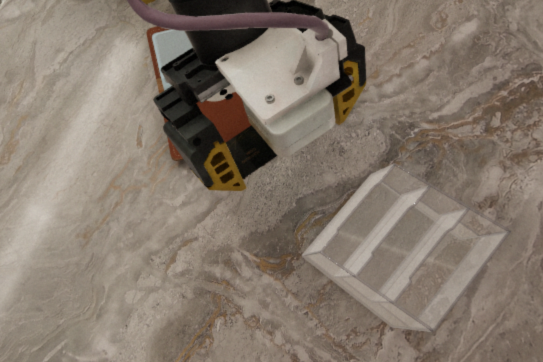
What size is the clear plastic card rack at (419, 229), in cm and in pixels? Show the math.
Physical size ≈ 10.8 cm
Opposite edges: (361, 302), (445, 192)
Size in pixels = √((445 - 361)² + (302 - 192)²) = 138 px
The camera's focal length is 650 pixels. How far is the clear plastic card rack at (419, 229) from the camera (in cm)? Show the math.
Depth = focal length · physical size / size in pixels = 650 · 10.8 / 138 = 50.9 cm
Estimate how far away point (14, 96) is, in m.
0.63
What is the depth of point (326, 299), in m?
0.53
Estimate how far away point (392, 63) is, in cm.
60.8
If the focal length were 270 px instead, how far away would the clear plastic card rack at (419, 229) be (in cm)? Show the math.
Depth = focal length · physical size / size in pixels = 270 · 10.8 / 138 = 21.1 cm
